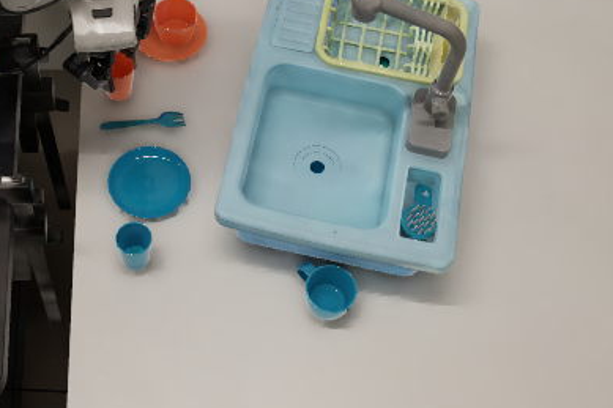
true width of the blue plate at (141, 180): 10.0 cm
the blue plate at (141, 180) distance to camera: 111.1 cm
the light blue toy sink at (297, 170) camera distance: 109.6 cm
